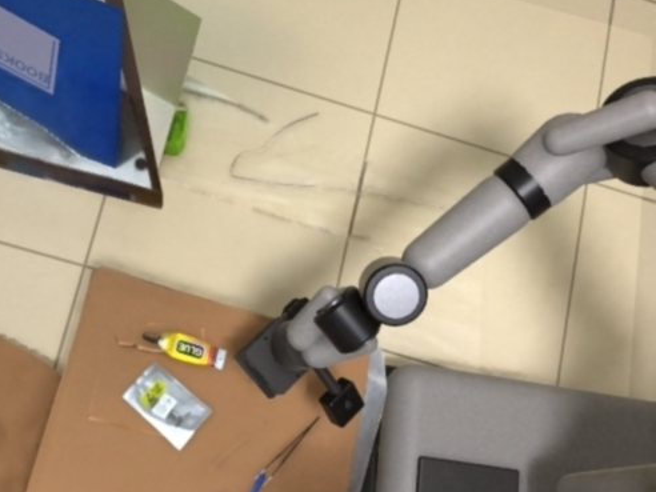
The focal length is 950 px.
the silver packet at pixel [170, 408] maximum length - 0.10m
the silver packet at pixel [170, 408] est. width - 0.06m
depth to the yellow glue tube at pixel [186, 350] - 1.23m
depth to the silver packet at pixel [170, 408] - 1.21m
